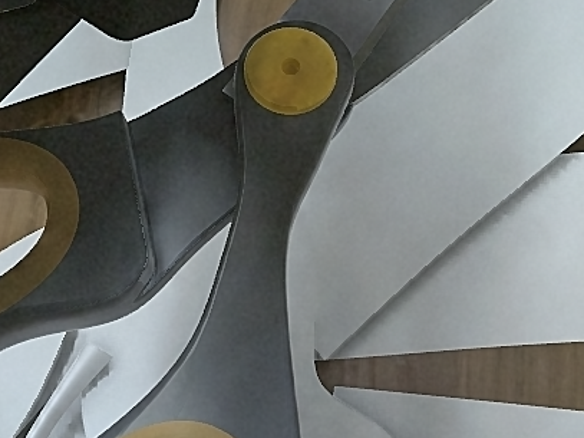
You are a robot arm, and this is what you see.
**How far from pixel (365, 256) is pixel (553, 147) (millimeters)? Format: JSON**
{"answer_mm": 88}

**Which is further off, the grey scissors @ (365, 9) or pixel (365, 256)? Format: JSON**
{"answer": "pixel (365, 256)"}

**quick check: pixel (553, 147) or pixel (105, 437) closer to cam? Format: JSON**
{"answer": "pixel (105, 437)"}

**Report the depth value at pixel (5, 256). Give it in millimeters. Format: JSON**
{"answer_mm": 319}

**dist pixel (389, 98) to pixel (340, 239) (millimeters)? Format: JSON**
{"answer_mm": 62}

